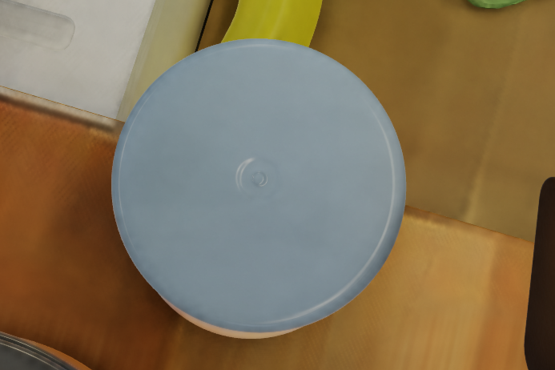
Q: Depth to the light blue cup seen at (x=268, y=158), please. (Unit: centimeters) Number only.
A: 9.8
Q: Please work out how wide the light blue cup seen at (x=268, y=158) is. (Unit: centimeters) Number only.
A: 3.7
